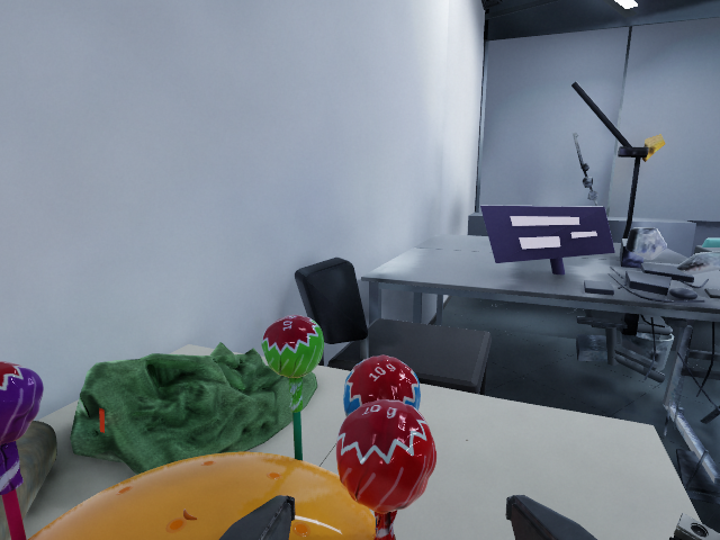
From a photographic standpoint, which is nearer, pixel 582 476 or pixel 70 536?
pixel 70 536

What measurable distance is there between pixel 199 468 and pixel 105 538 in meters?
0.039

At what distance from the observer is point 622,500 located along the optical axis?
1.401ft

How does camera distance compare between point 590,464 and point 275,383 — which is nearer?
point 590,464

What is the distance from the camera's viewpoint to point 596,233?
163.1cm

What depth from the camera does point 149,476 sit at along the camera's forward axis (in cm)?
16.8

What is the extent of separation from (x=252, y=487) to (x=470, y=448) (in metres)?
0.432

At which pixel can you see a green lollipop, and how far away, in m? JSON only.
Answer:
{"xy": [296, 333], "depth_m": 0.173}

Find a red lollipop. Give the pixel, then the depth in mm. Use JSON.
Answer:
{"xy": [395, 440], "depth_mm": 100}

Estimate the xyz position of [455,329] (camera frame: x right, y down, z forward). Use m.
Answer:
(0.310, 0.193, 1.318)

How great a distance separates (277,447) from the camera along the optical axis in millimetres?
528

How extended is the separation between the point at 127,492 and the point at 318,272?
872 millimetres

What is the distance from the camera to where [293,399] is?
18.8cm

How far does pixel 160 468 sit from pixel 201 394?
15.08 inches

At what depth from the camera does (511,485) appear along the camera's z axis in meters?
0.452

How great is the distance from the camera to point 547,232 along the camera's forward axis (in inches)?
66.98

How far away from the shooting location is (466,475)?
470 millimetres

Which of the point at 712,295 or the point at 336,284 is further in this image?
the point at 712,295

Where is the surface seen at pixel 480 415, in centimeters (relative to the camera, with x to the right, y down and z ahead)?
(17.6, 21.2, 58.9)
